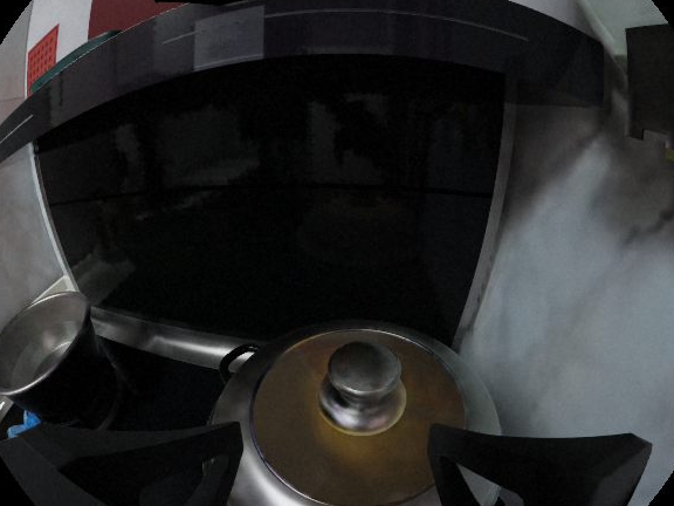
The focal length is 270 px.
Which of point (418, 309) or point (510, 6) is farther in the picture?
point (418, 309)

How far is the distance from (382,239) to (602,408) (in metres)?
0.306

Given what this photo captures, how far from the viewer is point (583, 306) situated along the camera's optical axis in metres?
0.166

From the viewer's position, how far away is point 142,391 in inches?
14.19

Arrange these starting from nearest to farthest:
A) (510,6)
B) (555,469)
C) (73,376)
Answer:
(555,469)
(510,6)
(73,376)

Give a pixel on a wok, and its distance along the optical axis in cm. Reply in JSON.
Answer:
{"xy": [226, 371], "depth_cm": 27.0}

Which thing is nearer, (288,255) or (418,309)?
(288,255)

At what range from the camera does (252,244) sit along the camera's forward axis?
36.4 cm

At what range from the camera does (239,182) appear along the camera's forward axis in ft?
1.060

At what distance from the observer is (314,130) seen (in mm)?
288

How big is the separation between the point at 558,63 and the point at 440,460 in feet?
0.768

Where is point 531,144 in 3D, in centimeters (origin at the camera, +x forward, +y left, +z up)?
(24.3, -22.4, 12.4)

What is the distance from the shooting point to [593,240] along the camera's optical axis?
6.20 inches

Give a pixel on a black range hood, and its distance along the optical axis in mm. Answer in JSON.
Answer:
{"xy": [346, 124], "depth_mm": 282}

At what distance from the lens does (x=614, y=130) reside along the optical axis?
11.8cm

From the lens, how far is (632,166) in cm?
10.7

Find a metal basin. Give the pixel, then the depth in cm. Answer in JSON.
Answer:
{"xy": [59, 344], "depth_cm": 28.9}

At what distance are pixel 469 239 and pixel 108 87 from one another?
1.404ft

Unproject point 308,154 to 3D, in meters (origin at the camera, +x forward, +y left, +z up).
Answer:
(0.301, 0.033, 0.114)

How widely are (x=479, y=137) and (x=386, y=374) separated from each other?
277 mm
